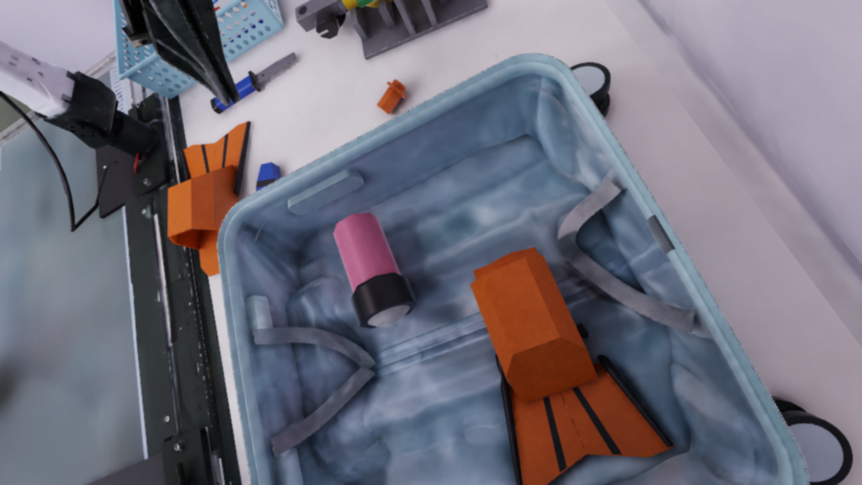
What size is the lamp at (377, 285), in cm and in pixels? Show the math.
Real size ≈ 13.6 cm
Edges: (354, 213), (391, 325)
Size in the image = √((391 − 354)² + (325 − 213)²) = 118 px
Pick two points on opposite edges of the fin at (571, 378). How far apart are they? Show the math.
Real size ≈ 19.9 cm
Edges: (537, 251), (592, 454)
Size in the image = √((592 − 537)² + (454 − 251)²) = 210 px
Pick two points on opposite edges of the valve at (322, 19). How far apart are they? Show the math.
Real size ≈ 7.2 cm
Edges: (296, 19), (344, 19)
Size in the image = 344 − 296 = 48 px
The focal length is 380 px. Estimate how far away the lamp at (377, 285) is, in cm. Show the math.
Distance = focal length × real size ÷ size in the image = 380 × 13.6 ÷ 118 = 43.8 cm
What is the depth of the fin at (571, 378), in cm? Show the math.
Distance = focal length × real size ÷ size in the image = 380 × 19.9 ÷ 210 = 36.0 cm
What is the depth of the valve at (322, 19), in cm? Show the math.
Distance = focal length × real size ÷ size in the image = 380 × 7.2 ÷ 48 = 57.0 cm
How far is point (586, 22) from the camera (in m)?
0.494
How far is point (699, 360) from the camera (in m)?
0.311
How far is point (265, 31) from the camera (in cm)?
66.3
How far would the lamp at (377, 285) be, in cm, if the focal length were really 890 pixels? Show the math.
Distance = focal length × real size ÷ size in the image = 890 × 13.6 ÷ 118 = 102.6 cm
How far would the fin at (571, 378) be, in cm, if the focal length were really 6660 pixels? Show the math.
Distance = focal length × real size ÷ size in the image = 6660 × 19.9 ÷ 210 = 631.1 cm
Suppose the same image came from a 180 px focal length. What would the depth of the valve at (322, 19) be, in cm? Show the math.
Distance = focal length × real size ÷ size in the image = 180 × 7.2 ÷ 48 = 27.0 cm
